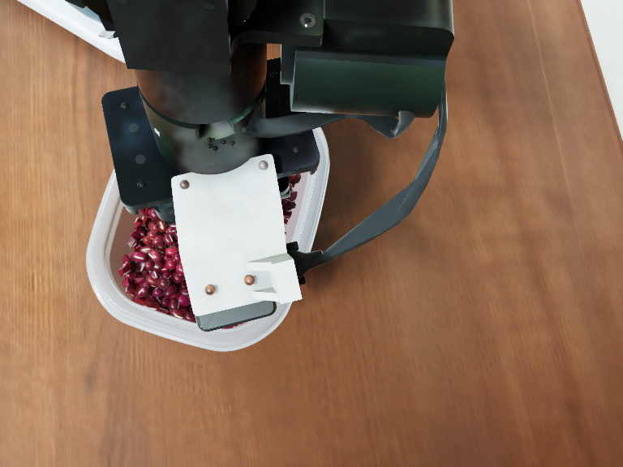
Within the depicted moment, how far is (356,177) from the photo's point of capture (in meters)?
0.524

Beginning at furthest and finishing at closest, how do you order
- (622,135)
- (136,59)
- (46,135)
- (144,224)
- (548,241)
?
1. (622,135)
2. (548,241)
3. (46,135)
4. (144,224)
5. (136,59)

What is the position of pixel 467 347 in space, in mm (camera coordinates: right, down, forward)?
(107, 78, 501)

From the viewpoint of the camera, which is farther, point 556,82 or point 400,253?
point 556,82

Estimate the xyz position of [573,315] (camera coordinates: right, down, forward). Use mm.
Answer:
(188, 59, 524)

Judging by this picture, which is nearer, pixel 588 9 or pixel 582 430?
pixel 582 430

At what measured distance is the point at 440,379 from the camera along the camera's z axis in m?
0.490

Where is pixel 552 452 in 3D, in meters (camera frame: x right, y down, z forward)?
(0.161, 0.147, 0.489)

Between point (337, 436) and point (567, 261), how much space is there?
216 mm

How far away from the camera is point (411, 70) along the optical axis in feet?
0.916

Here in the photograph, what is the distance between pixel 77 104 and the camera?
49.9 centimetres

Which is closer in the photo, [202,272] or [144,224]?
[202,272]

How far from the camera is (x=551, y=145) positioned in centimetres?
56.6

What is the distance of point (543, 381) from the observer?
1.653ft

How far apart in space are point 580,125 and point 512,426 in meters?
0.246

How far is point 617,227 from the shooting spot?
0.555 metres

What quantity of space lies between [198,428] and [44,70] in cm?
26.5

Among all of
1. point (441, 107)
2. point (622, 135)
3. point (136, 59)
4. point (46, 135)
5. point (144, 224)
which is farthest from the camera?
point (622, 135)

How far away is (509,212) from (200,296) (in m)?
0.278

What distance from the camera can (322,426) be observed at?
1.523 ft

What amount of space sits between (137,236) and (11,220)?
3.52 inches

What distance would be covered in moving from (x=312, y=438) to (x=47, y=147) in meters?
0.258

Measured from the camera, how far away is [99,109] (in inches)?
19.73
